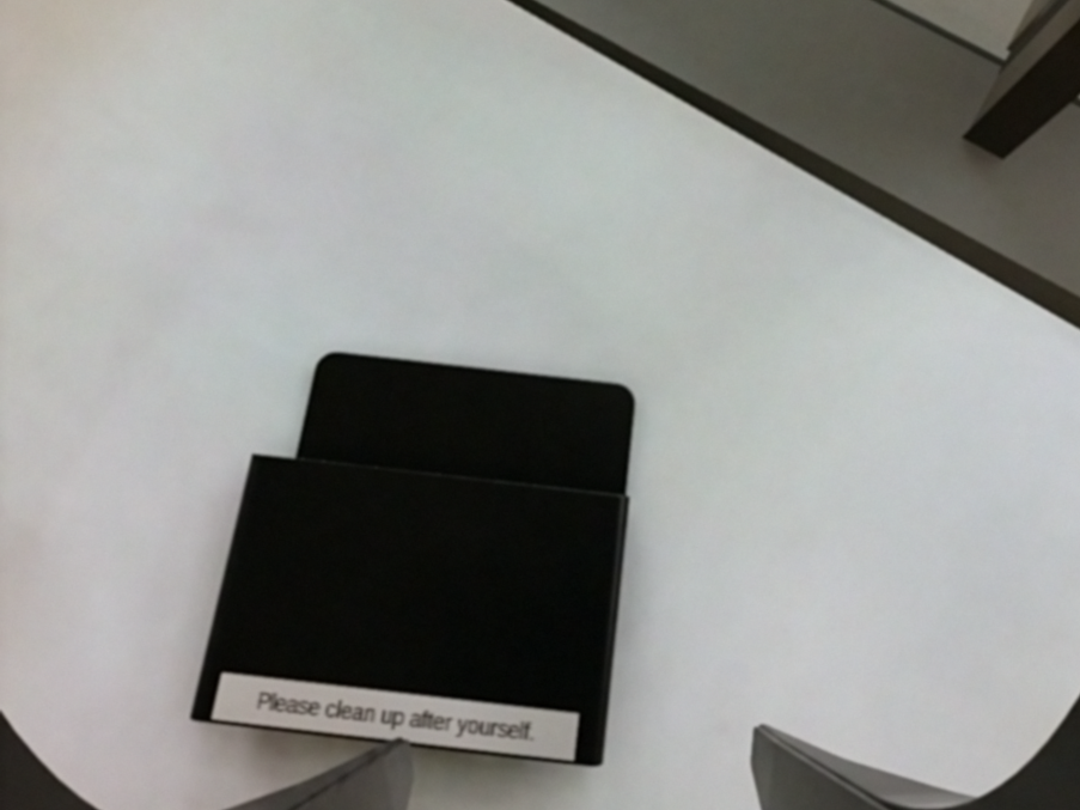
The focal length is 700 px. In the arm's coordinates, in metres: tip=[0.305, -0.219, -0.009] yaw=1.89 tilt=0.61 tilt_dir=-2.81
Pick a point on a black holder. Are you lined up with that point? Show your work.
Black holder: pixel (372, 628)
Going straight down, the gripper lands at: (586, 674)
Offset right in the picture: about -0.065 m
Offset up in the picture: about 0.015 m
Picture right, in the arm's axes = (cos(yaw), sin(yaw)) = (cos(1.89), sin(1.89)) = (-0.314, 0.949)
Picture up, in the arm's axes = (-sin(yaw), cos(yaw)) = (-0.949, -0.314)
Move = offset right * picture right + offset up * picture up = -0.065 * (-0.314, 0.949) + 0.015 * (-0.949, -0.314) = (0.006, -0.066) m
Goal = tip + move = (0.305, -0.219) + (0.006, -0.066) = (0.311, -0.285) m
Length of the move = sqrt(0.006^2 + (-0.066)^2) = 0.066 m
Lined up (within 0.02 m)? 0.066 >= 0.02, so no
